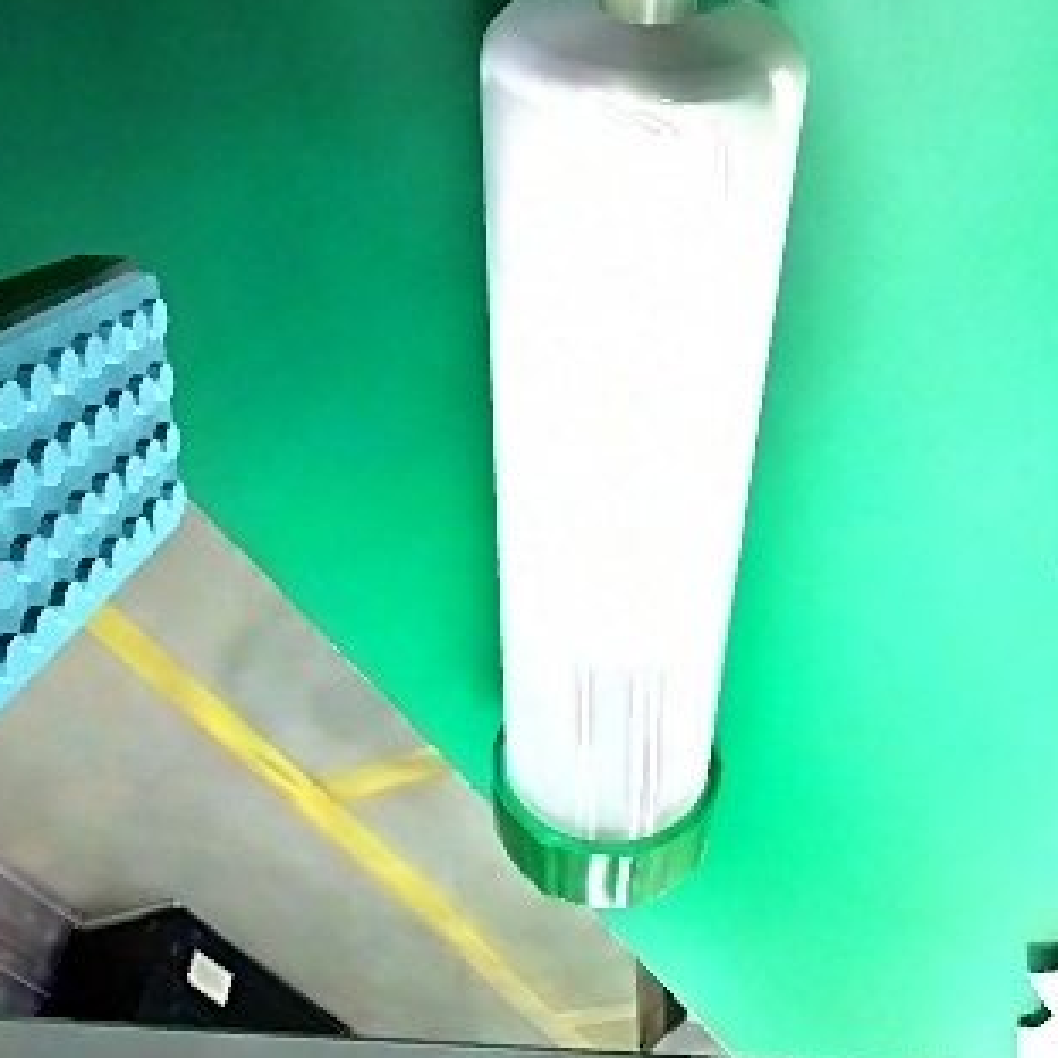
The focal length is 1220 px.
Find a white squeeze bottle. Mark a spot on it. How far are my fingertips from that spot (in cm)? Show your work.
Where the fingertips would meet: at (635, 397), depth ≈ 11.3 cm
White squeeze bottle: at (583, 175), depth ≈ 15.2 cm
Ahead = object depth − fingertip depth = 15.2 − 11.3 = 3.9 cm
Right of the fingertips ≈ -0.6 cm
Down from the fingertips ≈ -3.4 cm
Total distance = √(ahead² + right² + down²) = √(3.9² + (-0.6)² + (-3.4)²) = 5.2 cm
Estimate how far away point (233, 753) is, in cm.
151.5
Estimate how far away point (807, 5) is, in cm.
17.8
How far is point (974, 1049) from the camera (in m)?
0.414
